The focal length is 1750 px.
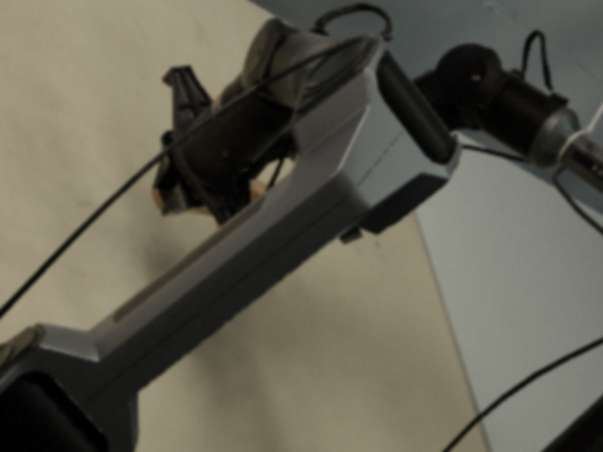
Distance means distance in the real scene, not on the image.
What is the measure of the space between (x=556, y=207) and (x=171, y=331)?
62.41 inches

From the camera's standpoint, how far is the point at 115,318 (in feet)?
3.410

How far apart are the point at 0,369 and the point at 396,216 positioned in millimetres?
254

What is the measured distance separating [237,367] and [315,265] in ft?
0.831

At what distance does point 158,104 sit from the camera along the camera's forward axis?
171.2cm

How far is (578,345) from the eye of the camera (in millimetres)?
2346

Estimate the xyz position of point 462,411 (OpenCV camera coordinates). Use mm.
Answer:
(180, 208, 1962)

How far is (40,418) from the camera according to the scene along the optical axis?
3.326 feet

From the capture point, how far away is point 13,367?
1006mm

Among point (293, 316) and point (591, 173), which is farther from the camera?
point (293, 316)

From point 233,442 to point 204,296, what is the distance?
1.785 ft

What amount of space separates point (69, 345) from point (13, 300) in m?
0.042

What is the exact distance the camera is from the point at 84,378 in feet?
3.335

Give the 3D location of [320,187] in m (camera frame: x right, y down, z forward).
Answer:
(0.011, -0.022, 1.011)

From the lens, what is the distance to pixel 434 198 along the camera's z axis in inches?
85.45

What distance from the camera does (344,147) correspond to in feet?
3.349

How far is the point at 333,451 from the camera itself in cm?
167.9

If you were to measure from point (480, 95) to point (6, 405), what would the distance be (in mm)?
625

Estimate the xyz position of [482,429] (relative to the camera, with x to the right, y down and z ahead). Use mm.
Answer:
(204, 230, 1980)
